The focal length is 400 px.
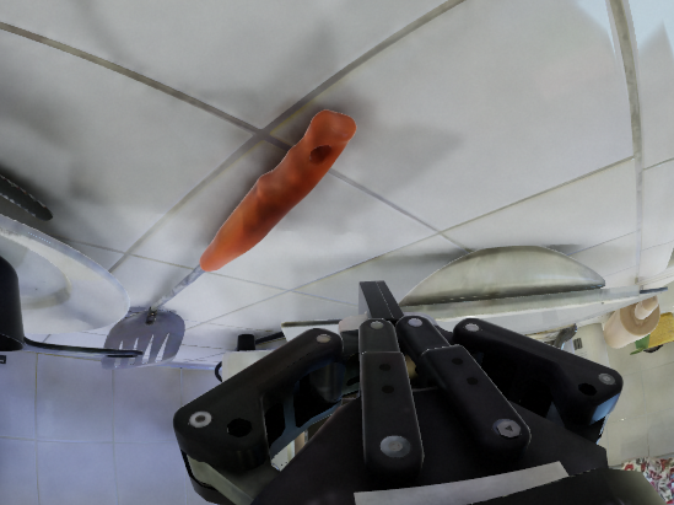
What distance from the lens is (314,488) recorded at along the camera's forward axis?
6.7 centimetres

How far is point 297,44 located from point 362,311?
10.6cm

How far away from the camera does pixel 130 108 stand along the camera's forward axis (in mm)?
92

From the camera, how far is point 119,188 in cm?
12.6

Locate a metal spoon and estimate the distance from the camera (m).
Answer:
(12, 194), 0.109 m

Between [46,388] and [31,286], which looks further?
[46,388]

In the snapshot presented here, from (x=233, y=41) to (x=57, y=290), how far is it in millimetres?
184

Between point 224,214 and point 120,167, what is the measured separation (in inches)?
1.91

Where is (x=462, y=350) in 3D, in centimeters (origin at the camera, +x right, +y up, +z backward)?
(3.5, -2.6, -10.2)

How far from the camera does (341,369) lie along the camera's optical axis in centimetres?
11.8

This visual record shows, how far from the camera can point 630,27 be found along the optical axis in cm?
7.5

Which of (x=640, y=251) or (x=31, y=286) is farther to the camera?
(x=640, y=251)

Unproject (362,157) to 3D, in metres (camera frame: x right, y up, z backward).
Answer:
(0.009, 0.031, -0.129)

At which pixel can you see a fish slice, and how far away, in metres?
[238, 231], 0.137 metres

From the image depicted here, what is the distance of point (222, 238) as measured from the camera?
145 mm

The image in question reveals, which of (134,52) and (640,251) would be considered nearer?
(134,52)

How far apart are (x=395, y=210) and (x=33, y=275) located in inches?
7.38

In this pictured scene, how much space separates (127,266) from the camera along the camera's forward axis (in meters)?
0.192

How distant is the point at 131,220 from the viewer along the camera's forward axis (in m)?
0.149
